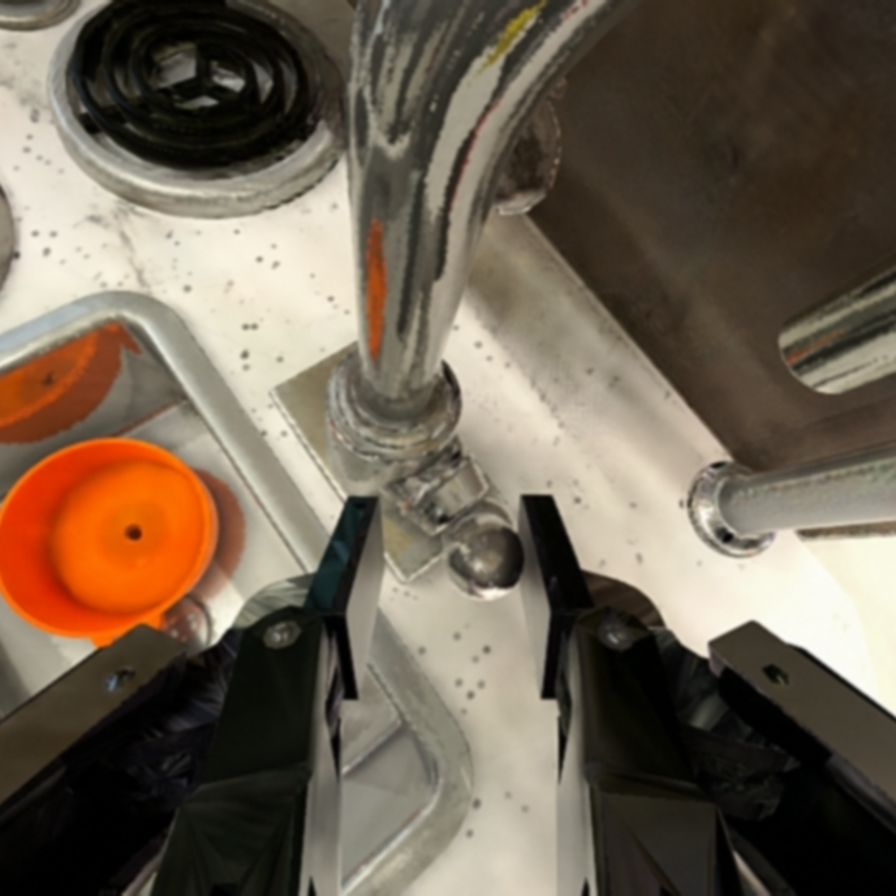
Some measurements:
Compared with the fingertips, the orange pan located at (87, 559) sits off to the side by 17.9 centimeters to the left.
Measured along the approach axis, the fingertips are short of the orange pan located at (87, 559) by 8.5 centimeters.
The gripper's remaining advance to be level with the point at (447, 369) is 3.1 centimeters.
